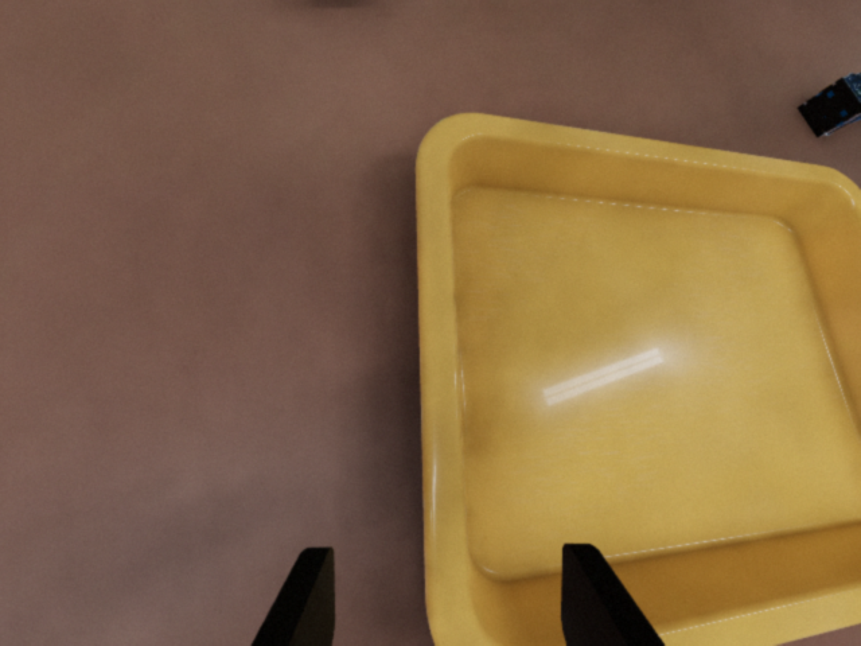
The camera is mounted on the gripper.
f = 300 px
(1) Measure how far the spot at pixel (856,462) is from the gripper's fingertips. Round it. Say it as you would aloud.
Solution: Thirty-one centimetres
(2) Give the straight-line distance between the spot at pixel (592,304) and the tool tip. Round it. Say it as you would aloud.
Solution: Seventeen centimetres
(3) Which side would I find the spot at pixel (575,34) on relative to my fingers, left or right?
Solution: Right
(4) In the eye-in-hand camera, how far vertically is the spot at pixel (575,34) from the gripper's approach line? Round it. Say it as you would aloud.
Solution: Twenty-nine centimetres up
(5) Robot self-check: advance 9 centimetres in gripper direction; still short of the spot at pixel (575,34)?
Solution: Yes
